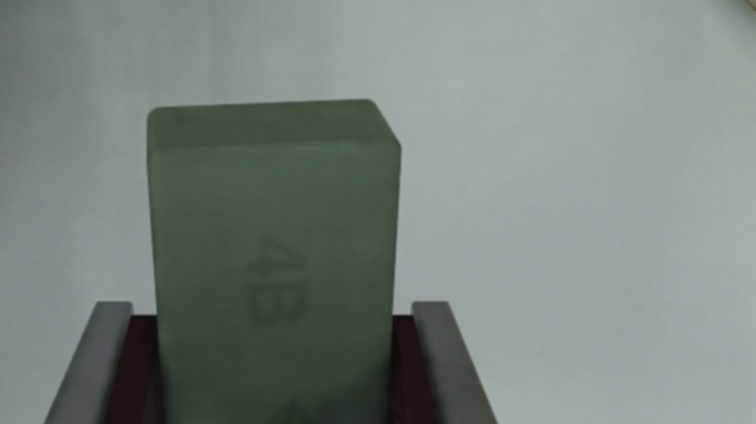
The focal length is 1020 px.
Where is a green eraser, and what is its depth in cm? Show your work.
Pixel: (286, 366)
Endpoints: (159, 353), (390, 353)
Size in pixels = 390 - 159 = 231 px
Physical size ~ 2.0 cm
Depth = focal length * physical size / size in pixels = 1020 * 2.0 / 231 = 8.8 cm
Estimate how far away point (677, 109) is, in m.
0.214
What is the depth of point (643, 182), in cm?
22.1
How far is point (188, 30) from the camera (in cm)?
19.4
